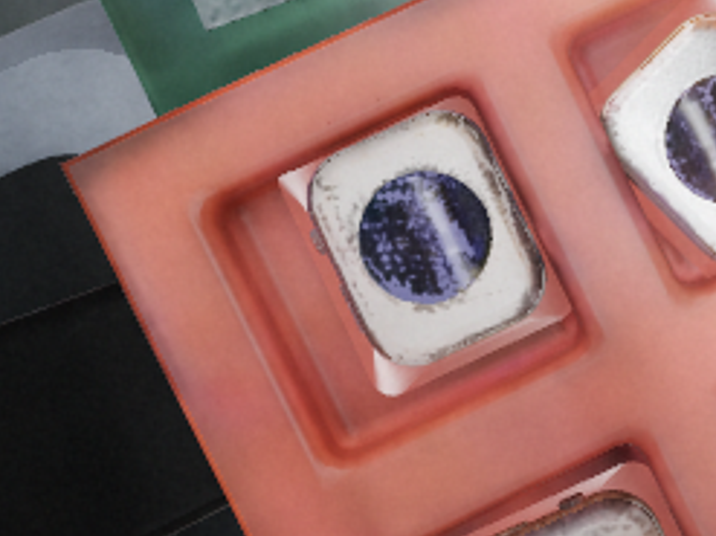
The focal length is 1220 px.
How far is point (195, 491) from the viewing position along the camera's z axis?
2.089 ft

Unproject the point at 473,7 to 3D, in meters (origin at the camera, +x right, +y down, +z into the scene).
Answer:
(0.023, -0.050, 0.234)

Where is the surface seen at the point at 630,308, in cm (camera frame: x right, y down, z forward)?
(5.3, 0.8, 23.1)

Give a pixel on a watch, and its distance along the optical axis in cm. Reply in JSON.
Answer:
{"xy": [389, 221], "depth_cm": 23.9}

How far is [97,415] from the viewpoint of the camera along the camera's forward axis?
626 millimetres

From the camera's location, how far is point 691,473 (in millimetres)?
229

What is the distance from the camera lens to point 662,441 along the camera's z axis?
23.0cm

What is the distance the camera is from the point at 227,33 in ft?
0.88

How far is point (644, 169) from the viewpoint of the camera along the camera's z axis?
0.765 feet

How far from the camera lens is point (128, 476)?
62.5 cm

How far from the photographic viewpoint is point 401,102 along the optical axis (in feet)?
0.78
